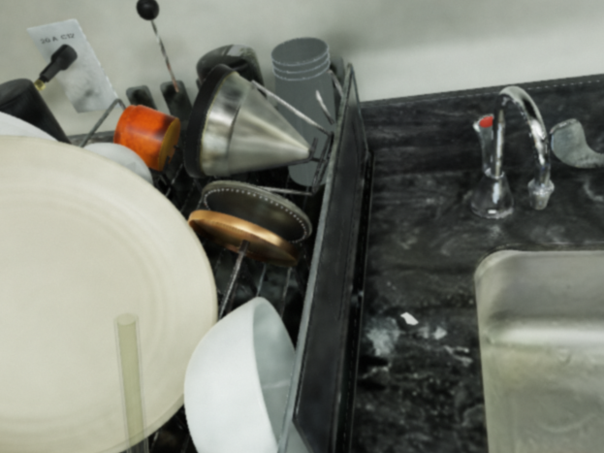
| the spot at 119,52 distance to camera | 55.8 cm |
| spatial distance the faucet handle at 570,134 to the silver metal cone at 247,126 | 28.6 cm |
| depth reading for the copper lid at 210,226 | 38.3 cm |
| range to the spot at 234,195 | 37.2 cm |
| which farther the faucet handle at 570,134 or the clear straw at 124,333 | the faucet handle |
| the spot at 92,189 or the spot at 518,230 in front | the spot at 92,189 |
